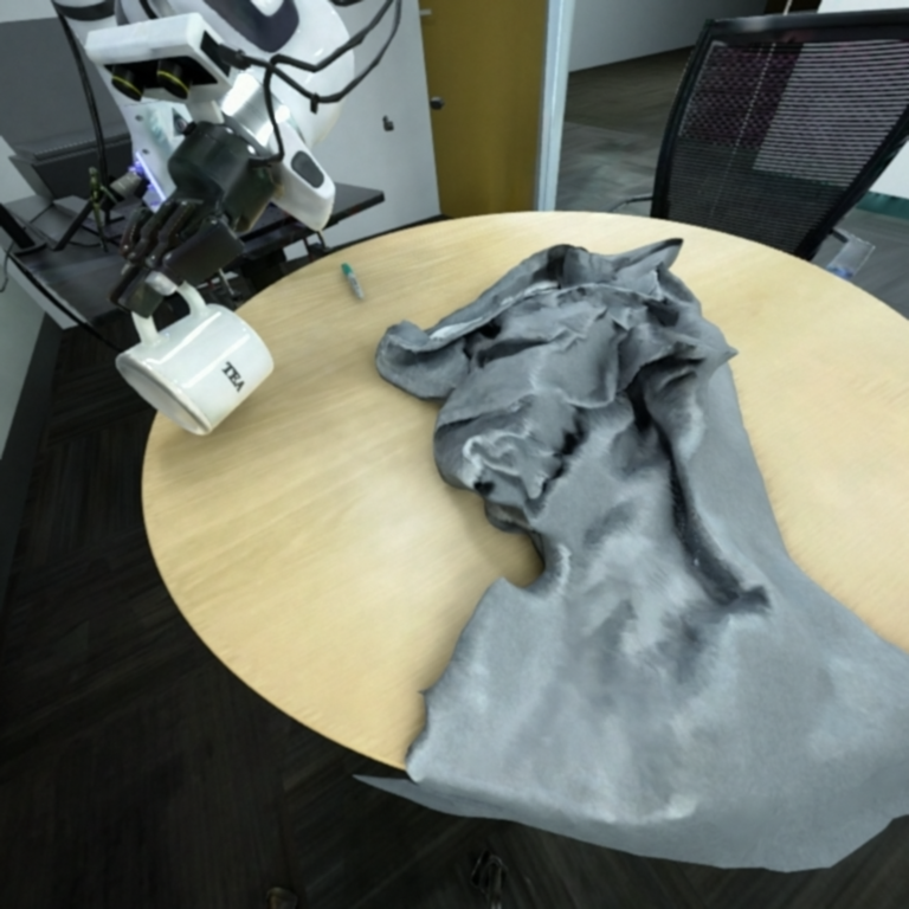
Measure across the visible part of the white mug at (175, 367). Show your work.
Physical size ≈ 12.6 cm
Opposite edges: (145, 398), (231, 312)
Apparent size = √((231 - 145)² + (398 - 312)²) = 122 px
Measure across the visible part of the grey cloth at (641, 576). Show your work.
Physical size ≈ 54.4 cm
Opposite edges: (627, 852), (660, 241)
Apparent size = √((660 - 627)² + (852 - 241)²) = 612 px
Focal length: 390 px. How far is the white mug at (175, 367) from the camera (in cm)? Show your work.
Distance = focal length × physical size / apparent size = 390 × 12.6 / 122 = 40.3 cm
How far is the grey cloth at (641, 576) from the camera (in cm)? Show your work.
Distance = focal length × physical size / apparent size = 390 × 54.4 / 612 = 34.7 cm
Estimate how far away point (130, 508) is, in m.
1.352
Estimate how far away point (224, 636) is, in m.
0.287
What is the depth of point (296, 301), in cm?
63.1
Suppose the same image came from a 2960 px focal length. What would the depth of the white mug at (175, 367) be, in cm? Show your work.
Distance = focal length × physical size / apparent size = 2960 × 12.6 / 122 = 305.7 cm
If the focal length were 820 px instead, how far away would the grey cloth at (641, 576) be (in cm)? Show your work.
Distance = focal length × physical size / apparent size = 820 × 54.4 / 612 = 72.9 cm
